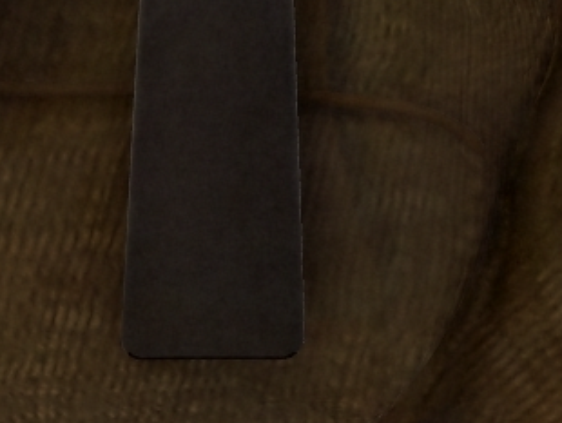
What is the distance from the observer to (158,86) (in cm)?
21.7

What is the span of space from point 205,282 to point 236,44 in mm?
69

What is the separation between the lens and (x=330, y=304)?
0.23m

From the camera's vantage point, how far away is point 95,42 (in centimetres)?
24.5

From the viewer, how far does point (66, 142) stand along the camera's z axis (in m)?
0.23

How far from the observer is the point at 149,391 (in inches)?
8.72

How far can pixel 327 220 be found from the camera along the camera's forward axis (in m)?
0.24

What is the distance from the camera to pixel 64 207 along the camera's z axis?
224mm

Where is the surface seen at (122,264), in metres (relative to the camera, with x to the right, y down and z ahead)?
(-0.045, 0.015, 0.224)

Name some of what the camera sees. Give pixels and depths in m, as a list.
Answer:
- dark grey remote (189, 207): 0.202 m

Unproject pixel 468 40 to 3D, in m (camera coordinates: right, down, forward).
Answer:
(0.057, -0.052, 0.259)

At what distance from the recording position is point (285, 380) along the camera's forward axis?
23.0cm
